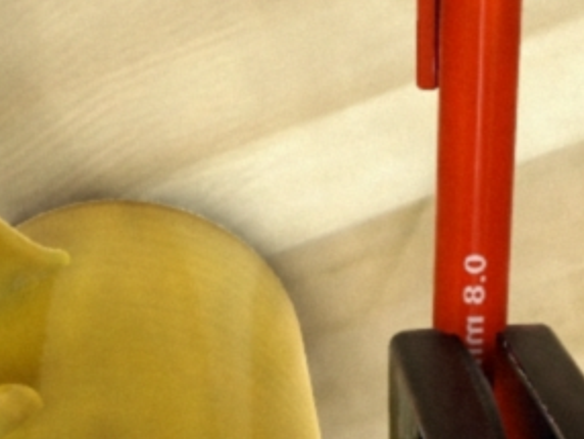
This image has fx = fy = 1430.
Query: So how far away from us is the red pen located at <476, 74> in this picture, in m?
Result: 0.152 m
Query: How far away from the viewer does the point at <570, 199> sit, in m?
Result: 0.316 m
Query: What depth does the camera see the point at <376, 437> at, in m?
Result: 0.342 m
Query: The point at <231, 174> is how far from the camera, in m?
Result: 0.308 m
Query: Work out how much farther the point at <54, 74> lies from the camera than the point at <170, 366> does. Give it in m.
Result: 0.049 m
Query: For this image, is the point at <11, 41> less than 0.49 m away from the camera? Answer yes or no.
Result: yes
Query: Work out how far the point at <78, 101> is from the camera's viewpoint. Give it in m.
Result: 0.298 m
